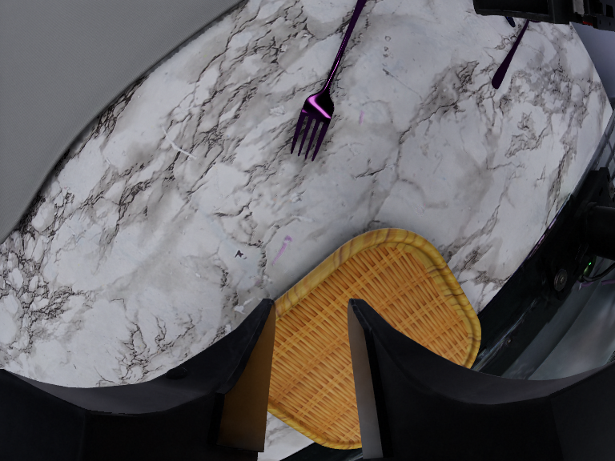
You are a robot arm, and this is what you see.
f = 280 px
How far from the camera would you say the purple fork at (317,101) is, in cm?
20.4 cm
How far from the camera would you say the purple utensil at (496,82) is, in cm?
21.7 cm
How far from the camera would you say the surface at (133,256) is, in cm?
20.7 cm
How far from the camera would you say the surface at (464,185) is, in cm?
23.1 cm
